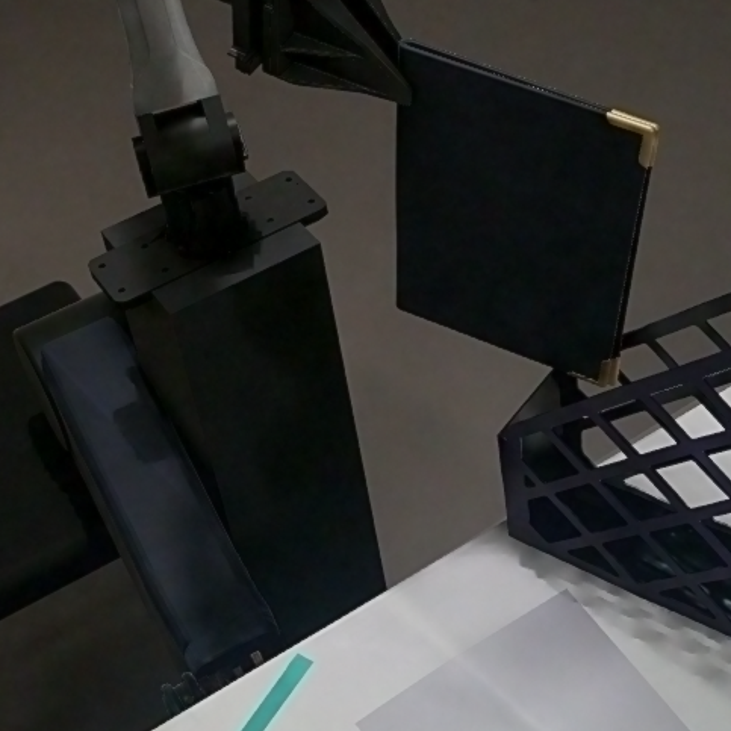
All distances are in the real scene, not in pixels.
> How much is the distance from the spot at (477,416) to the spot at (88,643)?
roughly 60cm
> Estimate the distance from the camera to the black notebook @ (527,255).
roughly 96cm
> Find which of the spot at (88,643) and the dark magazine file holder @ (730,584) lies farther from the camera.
the spot at (88,643)
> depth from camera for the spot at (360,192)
roughly 263cm
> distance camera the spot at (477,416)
roughly 222cm
